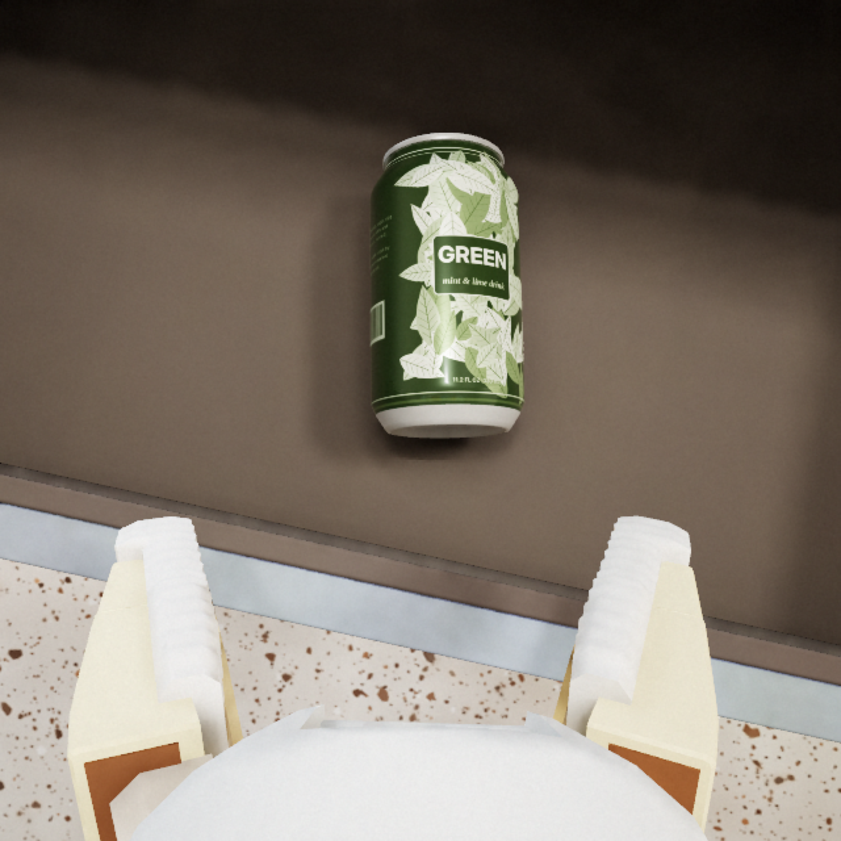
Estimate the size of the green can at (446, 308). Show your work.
Real size ~ 13.1 cm
Edges: (445, 132), (447, 437)
Apparent size = sqrt((447 - 445)**2 + (437 - 132)**2) = 305 px
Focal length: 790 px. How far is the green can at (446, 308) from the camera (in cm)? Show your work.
Distance = focal length * real size / apparent size = 790 * 13.1 / 305 = 33.9 cm
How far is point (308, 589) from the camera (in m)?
0.264
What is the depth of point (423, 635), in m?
0.262
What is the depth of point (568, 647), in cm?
26.2
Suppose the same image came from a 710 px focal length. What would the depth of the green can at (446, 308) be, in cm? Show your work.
Distance = focal length * real size / apparent size = 710 * 13.1 / 305 = 30.5 cm
